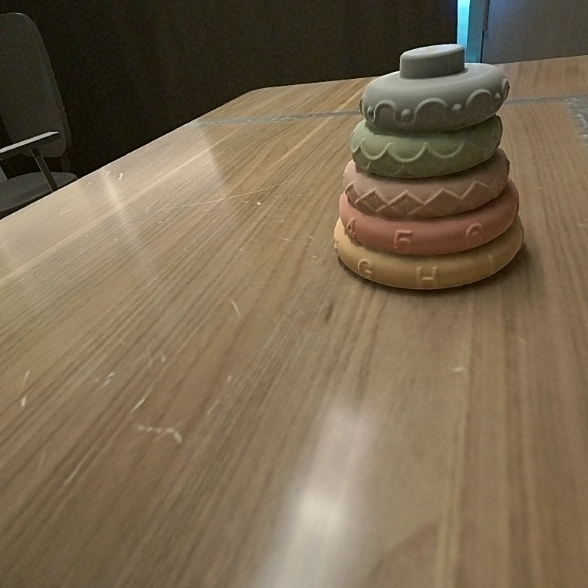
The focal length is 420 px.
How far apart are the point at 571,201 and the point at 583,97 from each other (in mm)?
237

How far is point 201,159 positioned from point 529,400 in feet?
1.255

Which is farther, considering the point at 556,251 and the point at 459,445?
the point at 556,251

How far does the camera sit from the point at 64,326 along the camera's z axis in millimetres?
218

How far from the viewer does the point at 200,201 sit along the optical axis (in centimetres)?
33.5

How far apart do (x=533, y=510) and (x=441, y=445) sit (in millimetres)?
28

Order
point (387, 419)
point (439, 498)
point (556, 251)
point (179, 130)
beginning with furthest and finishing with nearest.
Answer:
point (179, 130)
point (556, 251)
point (387, 419)
point (439, 498)

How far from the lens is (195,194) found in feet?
1.148

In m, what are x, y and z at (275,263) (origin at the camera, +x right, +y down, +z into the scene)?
(-0.010, -0.017, 0.237)

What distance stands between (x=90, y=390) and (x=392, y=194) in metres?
0.151

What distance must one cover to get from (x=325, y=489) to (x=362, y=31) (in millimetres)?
1850

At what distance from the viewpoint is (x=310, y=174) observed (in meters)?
0.346

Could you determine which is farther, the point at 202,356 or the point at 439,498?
the point at 202,356

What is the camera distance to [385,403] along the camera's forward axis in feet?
0.481

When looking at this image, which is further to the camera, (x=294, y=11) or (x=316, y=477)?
(x=294, y=11)

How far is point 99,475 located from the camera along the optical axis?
141 millimetres

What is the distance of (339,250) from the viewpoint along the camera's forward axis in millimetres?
218

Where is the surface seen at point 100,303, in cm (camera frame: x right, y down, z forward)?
(-10.6, 0.5, 23.1)

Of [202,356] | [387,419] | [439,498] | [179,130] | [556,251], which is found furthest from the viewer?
[179,130]

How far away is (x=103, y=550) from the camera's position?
120 mm

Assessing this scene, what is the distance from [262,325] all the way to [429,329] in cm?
7.3

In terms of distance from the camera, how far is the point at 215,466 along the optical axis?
137 mm

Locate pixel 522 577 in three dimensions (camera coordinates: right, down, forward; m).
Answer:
(0.054, 0.067, 0.099)
